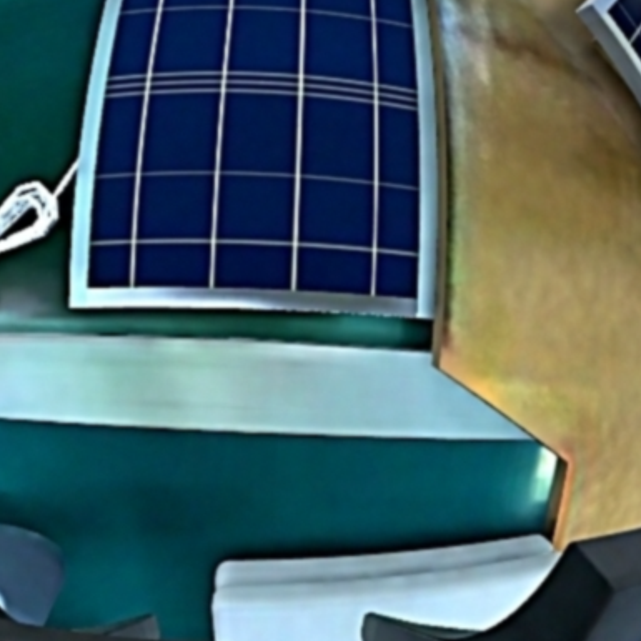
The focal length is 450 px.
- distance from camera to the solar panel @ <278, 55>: 19.7 centimeters
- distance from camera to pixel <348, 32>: 20.2 centimeters
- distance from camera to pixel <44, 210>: 18.4 centimeters
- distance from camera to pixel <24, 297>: 19.2 centimeters
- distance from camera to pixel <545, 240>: 20.7 centimeters
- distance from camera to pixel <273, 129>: 19.7 centimeters
